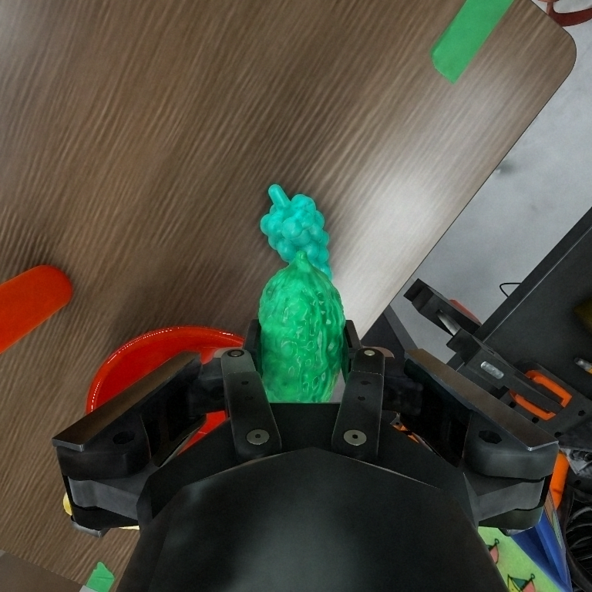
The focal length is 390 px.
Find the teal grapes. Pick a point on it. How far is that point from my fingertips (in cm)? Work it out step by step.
Where the fingertips would meet: pixel (301, 337), depth ≈ 20.4 cm
Teal grapes: pixel (287, 232), depth ≈ 23.8 cm
Forward = object depth - fingertip depth = 23.8 - 20.4 = 3.4 cm
Right of the fingertips ≈ -0.8 cm
Down from the fingertips ≈ -6.0 cm
Total distance = sqrt(forward^2 + right^2 + down^2) = sqrt(3.4^2 + (-0.8)^2 + (-6.0)^2) = 6.9 cm
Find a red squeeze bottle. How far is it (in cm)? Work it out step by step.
Location: (22, 298)
Edge pixels: (8, 280), (40, 323)
Size in pixels = sqrt((40 - 8)^2 + (323 - 280)^2) = 54 px
Physical size ≈ 3.4 cm
Distance from the camera = focal length * physical size / size in pixels = 390 * 3.4 / 54 = 24.6 cm
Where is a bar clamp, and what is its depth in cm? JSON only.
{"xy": [484, 363], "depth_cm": 26.2}
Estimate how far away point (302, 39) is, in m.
0.246
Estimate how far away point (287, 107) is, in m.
0.258
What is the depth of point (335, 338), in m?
0.177
